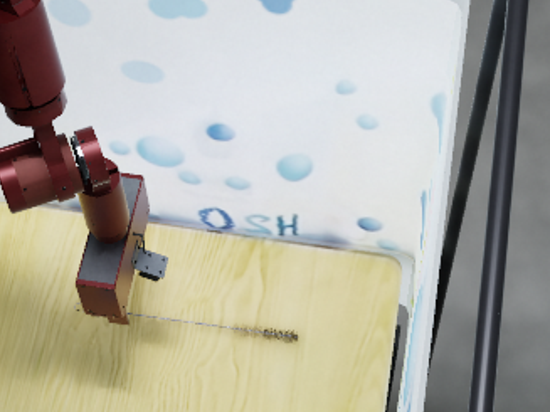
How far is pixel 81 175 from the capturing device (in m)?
1.345

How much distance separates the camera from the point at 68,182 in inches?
51.08

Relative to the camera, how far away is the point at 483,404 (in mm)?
931

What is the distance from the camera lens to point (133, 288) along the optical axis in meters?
1.691

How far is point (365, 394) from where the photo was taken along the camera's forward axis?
5.296ft

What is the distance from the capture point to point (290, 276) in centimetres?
169.6

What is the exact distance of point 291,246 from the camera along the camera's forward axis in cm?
171.8

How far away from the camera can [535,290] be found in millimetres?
2508

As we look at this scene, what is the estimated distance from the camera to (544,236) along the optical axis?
256.6 centimetres
